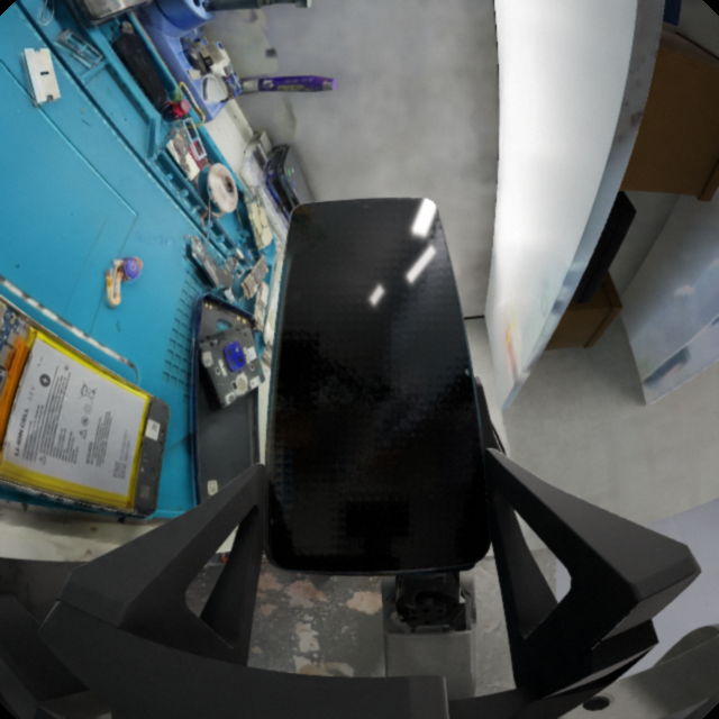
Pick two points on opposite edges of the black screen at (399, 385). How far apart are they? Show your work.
True size ~ 7.6 cm
Endpoints: (268, 389), (475, 384)
Apparent size = sqrt((475 - 268)**2 + (389 - 384)**2) = 207 px
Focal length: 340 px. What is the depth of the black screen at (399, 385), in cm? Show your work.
Depth = focal length * true size / apparent size = 340 * 7.6 / 207 = 12.5 cm
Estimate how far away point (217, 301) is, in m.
0.264
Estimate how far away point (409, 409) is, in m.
0.117
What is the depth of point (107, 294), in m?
0.159
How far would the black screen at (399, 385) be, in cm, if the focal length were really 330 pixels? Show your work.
Depth = focal length * true size / apparent size = 330 * 7.6 / 207 = 12.1 cm
